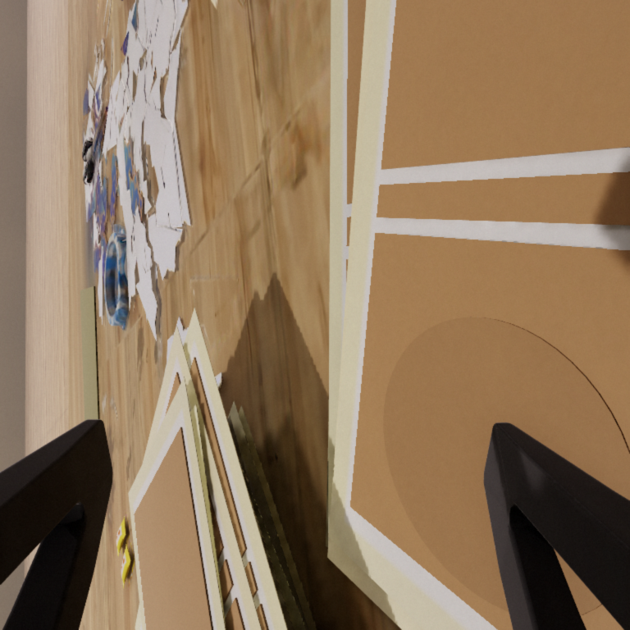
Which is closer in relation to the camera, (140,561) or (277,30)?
(277,30)

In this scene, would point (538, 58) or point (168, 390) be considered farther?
point (168, 390)

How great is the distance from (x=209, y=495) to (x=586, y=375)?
19.0 centimetres

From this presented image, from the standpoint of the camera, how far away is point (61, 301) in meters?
1.300

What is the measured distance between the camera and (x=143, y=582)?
382 millimetres

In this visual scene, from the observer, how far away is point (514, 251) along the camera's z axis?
0.165m

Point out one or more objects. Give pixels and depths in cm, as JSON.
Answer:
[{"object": "green board", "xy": [89, 352], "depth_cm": 91.6}, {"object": "card scrap", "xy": [133, 111], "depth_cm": 64.5}]

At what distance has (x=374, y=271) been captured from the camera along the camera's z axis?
225mm

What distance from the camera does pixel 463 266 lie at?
183mm

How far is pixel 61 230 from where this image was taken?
1314 mm

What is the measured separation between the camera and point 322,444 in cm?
28.1

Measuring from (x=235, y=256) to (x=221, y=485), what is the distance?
0.152 metres

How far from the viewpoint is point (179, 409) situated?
31.8cm

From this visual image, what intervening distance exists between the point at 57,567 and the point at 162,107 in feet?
1.669

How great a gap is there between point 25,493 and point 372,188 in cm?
17.1

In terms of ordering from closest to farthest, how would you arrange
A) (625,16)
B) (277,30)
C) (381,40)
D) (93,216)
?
(625,16)
(381,40)
(277,30)
(93,216)

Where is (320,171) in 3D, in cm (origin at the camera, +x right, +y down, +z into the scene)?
(0.2, -6.4, 28.6)

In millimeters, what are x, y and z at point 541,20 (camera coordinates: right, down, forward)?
(56, -72, 158)
